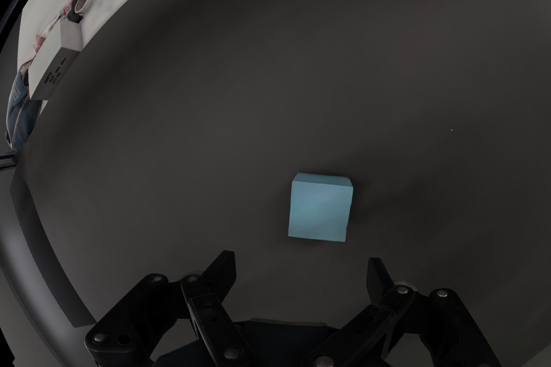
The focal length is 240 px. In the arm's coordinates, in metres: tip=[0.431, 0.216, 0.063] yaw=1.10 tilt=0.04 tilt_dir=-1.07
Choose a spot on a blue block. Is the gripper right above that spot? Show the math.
Blue block: pixel (314, 214)
Going straight down, the gripper lands at: (310, 220)
Offset right in the image ≈ 0.004 m
Offset up in the image ≈ 0.006 m
Image right, in the arm's axes = (cos(yaw), sin(yaw)) = (cos(1.10), sin(1.10)) = (0.454, 0.891)
Image up, in the arm's axes = (-sin(yaw), cos(yaw)) = (-0.891, 0.454)
Move = offset right × image right + offset up × image up = 0.004 × (0.454, 0.891) + 0.006 × (-0.891, 0.454) = (-0.004, 0.006) m
New position = tip + move = (0.431, 0.216) + (-0.004, 0.006) = (0.427, 0.222) m
Length of the move = √((-0.004)² + 0.006²) = 0.007 m
Lined up (within 0.02 m)? 0.007 < 0.02, so yes
